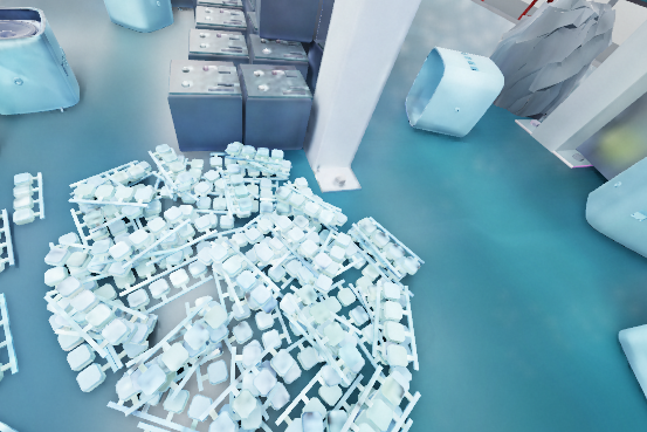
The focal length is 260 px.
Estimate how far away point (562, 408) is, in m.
0.163
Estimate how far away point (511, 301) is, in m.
0.204
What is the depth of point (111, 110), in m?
0.279
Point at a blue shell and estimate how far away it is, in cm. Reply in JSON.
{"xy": [442, 91], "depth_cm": 28.8}
